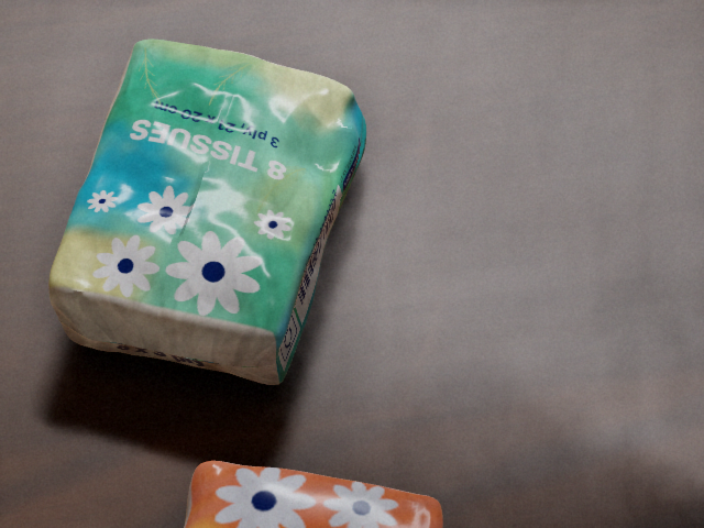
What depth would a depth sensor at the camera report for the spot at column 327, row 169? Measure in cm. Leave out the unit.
60.9
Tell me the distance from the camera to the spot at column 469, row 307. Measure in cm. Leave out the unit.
60.8
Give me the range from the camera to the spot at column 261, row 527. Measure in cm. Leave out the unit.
54.1
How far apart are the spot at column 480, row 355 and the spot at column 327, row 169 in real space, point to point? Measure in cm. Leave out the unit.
5.3
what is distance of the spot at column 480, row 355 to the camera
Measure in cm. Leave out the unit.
60.0
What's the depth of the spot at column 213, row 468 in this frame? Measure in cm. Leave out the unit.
55.1
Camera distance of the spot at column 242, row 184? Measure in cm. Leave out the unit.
59.5
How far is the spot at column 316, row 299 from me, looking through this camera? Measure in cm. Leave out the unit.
60.9
